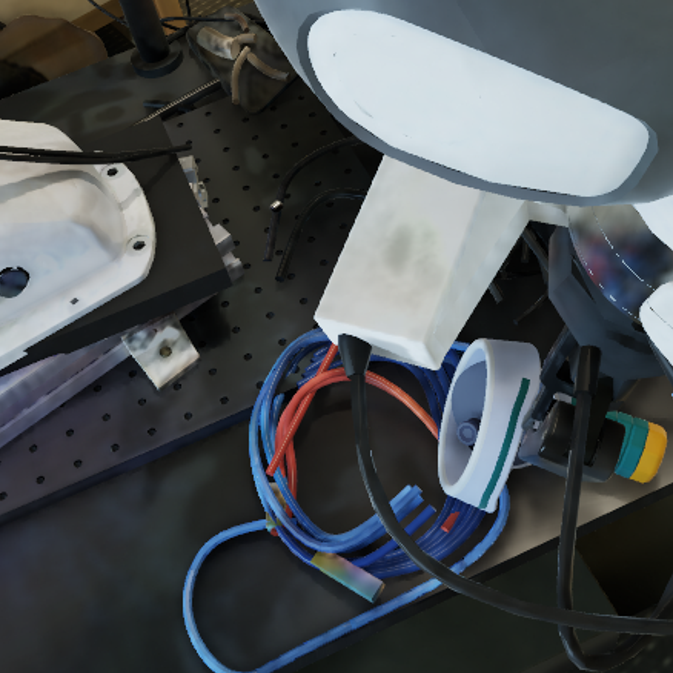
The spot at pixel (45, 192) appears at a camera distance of 54.8 centimetres.
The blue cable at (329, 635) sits 50.0 centimetres from the camera.
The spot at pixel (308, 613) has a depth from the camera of 51.5 centimetres.
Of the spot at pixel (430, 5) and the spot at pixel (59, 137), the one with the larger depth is the spot at pixel (59, 137).
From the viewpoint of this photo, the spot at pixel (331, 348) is 58.9 centimetres away.
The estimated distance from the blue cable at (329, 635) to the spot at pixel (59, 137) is 35.3 centimetres.
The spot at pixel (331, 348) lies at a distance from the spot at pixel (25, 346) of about 19.2 centimetres.
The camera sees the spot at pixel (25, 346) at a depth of 56.8 centimetres.
